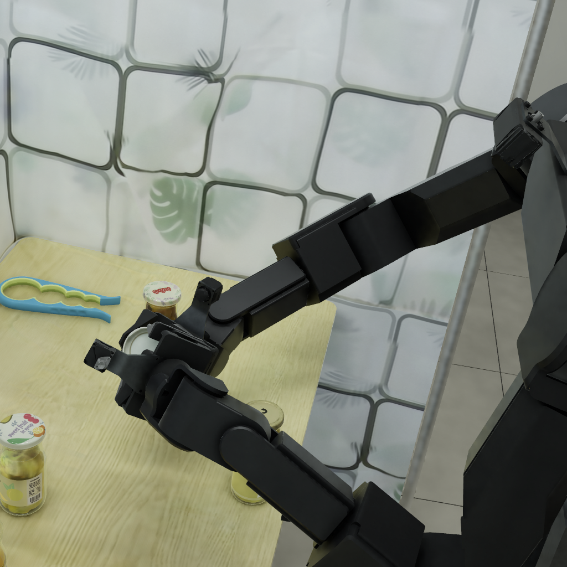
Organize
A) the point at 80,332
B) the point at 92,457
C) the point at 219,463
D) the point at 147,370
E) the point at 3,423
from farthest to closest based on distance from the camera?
the point at 80,332 > the point at 92,457 > the point at 3,423 > the point at 147,370 > the point at 219,463

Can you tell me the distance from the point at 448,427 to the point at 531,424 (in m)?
1.85

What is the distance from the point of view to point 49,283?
65.21 inches

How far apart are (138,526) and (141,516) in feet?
0.06

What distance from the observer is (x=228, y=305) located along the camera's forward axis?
1330 mm

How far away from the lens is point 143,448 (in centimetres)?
136.9

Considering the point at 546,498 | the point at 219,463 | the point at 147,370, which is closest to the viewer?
the point at 546,498

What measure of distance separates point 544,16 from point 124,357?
35.25 inches

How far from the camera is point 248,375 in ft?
5.06

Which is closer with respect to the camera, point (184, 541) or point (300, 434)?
point (184, 541)

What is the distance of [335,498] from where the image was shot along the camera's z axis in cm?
98.3

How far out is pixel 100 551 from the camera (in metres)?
1.21

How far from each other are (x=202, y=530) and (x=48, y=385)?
1.179 ft

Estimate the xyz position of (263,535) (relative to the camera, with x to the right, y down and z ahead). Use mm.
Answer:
(-26, 329, 1263)

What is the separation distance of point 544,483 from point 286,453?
0.26m

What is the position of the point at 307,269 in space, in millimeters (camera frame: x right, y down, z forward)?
(33, -19, 1369)

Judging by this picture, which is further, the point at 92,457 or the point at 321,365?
the point at 321,365

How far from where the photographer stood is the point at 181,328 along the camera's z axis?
1236 millimetres

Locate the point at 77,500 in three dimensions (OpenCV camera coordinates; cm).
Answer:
(-27.0, 28.6, 127.0)

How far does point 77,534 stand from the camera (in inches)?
48.17

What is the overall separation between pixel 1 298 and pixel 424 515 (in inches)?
49.25

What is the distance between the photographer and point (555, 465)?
873 mm

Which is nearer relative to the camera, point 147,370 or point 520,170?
point 147,370
